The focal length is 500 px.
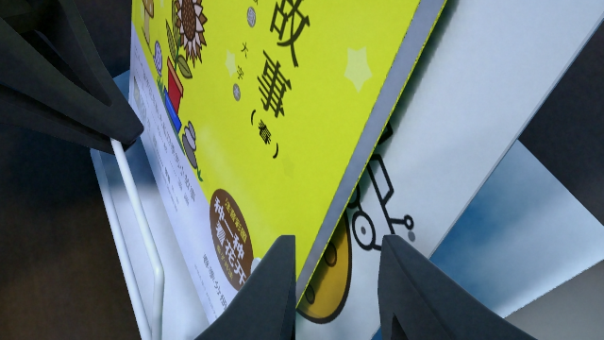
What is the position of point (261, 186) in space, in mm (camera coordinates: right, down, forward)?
(-10, 4, 126)

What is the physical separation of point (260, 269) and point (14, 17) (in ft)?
0.54

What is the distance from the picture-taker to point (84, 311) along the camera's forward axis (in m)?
0.21

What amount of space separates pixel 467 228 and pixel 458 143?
11.8cm

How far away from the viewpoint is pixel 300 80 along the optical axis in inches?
3.94

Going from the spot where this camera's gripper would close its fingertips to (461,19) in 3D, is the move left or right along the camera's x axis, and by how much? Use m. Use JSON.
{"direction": "right", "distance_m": 0.017}

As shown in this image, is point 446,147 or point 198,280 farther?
point 198,280

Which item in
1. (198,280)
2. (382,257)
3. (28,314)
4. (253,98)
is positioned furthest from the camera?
(28,314)

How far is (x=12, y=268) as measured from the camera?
0.750 feet

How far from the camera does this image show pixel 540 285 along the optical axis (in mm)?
171

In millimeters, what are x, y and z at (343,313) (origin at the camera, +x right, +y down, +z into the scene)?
(10, 34, 120)

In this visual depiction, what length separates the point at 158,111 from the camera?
0.665ft

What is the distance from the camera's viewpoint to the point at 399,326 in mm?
83

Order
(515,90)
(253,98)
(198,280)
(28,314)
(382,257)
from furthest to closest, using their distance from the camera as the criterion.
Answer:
(28,314) → (198,280) → (253,98) → (382,257) → (515,90)

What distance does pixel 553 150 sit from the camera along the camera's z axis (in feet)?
0.64

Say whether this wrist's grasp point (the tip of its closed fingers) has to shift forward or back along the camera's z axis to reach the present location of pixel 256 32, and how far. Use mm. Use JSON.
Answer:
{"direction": "forward", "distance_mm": 17}

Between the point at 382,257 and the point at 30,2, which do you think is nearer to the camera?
the point at 382,257

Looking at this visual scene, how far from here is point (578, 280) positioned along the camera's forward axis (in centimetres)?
17.0

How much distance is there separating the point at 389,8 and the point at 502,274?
13.1 centimetres

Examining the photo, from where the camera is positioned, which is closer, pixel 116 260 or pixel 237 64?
pixel 237 64

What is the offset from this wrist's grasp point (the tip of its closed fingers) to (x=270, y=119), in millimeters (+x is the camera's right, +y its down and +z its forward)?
(-14, -29, 20)

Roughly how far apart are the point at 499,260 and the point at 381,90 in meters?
0.12

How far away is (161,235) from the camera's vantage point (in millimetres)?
217

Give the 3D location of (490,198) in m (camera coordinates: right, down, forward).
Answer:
(0.072, 0.011, 0.191)

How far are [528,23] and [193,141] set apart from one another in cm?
12.1

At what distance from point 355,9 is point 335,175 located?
3.1 centimetres

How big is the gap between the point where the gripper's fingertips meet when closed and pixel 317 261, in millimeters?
22
